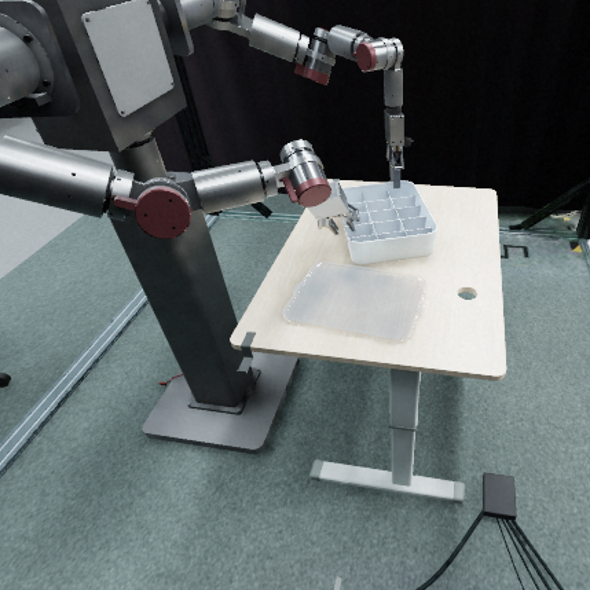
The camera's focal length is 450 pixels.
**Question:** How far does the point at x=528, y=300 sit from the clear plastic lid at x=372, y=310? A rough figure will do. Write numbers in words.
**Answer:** One hundred fifteen centimetres

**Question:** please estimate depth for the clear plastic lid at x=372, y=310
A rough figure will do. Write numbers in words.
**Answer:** One hundred two centimetres

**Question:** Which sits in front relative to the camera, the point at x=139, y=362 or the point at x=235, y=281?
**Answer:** The point at x=139, y=362

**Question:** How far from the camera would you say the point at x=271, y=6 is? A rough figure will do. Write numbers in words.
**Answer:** Two hundred eight centimetres

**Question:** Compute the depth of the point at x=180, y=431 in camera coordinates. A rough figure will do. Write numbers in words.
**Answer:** One hundred fifty-five centimetres

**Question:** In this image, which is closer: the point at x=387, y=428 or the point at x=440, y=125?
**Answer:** The point at x=387, y=428

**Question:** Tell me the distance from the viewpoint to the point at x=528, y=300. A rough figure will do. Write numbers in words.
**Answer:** One hundred eighty centimetres

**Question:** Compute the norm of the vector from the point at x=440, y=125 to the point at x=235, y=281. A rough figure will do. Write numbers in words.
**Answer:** One hundred twenty-eight centimetres

